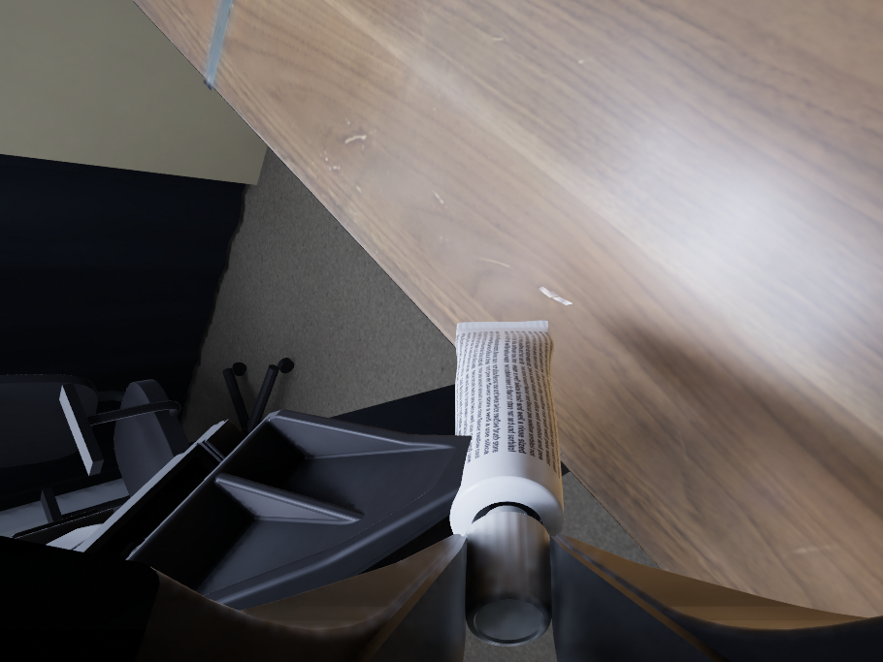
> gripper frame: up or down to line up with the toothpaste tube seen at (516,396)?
Up.
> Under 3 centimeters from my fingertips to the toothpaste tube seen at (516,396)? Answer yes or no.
No.
